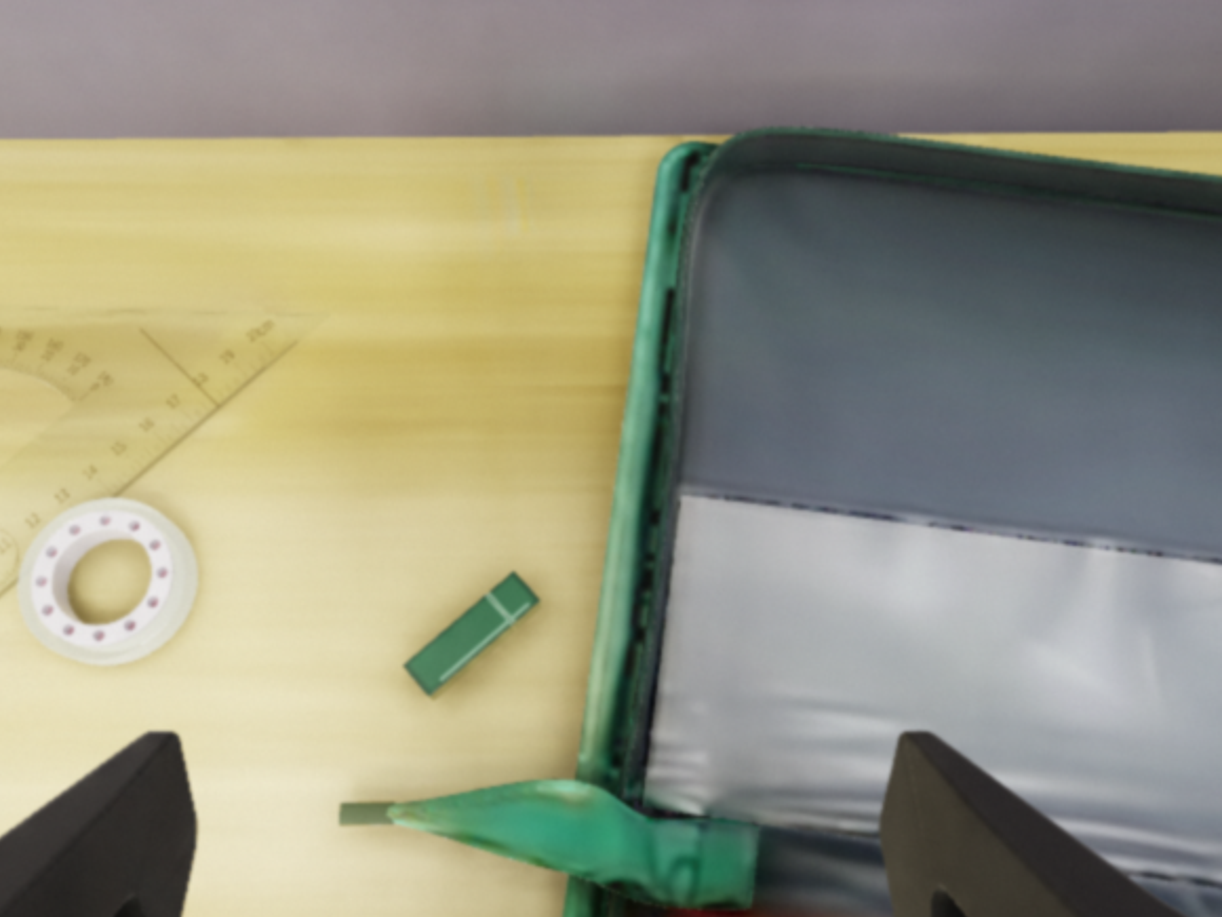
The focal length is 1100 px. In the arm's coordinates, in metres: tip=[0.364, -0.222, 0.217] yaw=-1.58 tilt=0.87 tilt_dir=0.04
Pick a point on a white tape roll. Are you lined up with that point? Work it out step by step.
White tape roll: pixel (89, 519)
Spot straight below the gripper: (577, 834)
Gap right in the image: about -0.133 m
Gap up in the image: about 0.082 m
Image right, in the arm's axes = (cos(yaw), sin(yaw)) = (cos(-1.58), sin(-1.58)) = (-0.009, -1.000)
Image up, in the arm's axes = (-sin(yaw), cos(yaw)) = (1.000, -0.009)
Move = gap right * image right + gap up * image up = -0.133 * (-0.009, -1.000) + 0.082 * (1.000, -0.009) = (0.083, 0.132) m
Goal = tip + move = (0.364, -0.222) + (0.083, 0.132) = (0.447, -0.090) m
Distance to move = sqrt(0.083^2 + 0.132^2) = 0.156 m
Lined up (within 0.02 m)? 0.156 >= 0.02, so no
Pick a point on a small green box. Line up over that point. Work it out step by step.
Small green box: pixel (443, 671)
Spot straight below the gripper: (577, 834)
Gap right in the image: about -0.035 m
Gap up in the image: about 0.042 m
Image right, in the arm's axes = (cos(yaw), sin(yaw)) = (cos(-1.58), sin(-1.58)) = (-0.009, -1.000)
Image up, in the arm's axes = (-sin(yaw), cos(yaw)) = (1.000, -0.009)
Move = gap right * image right + gap up * image up = -0.035 * (-0.009, -1.000) + 0.042 * (1.000, -0.009) = (0.042, 0.035) m
Goal = tip + move = (0.364, -0.222) + (0.042, 0.035) = (0.406, -0.187) m
Distance to move = sqrt(0.042^2 + 0.035^2) = 0.055 m
Lined up before moving (within 0.02 m)? 0.055 >= 0.02, so no
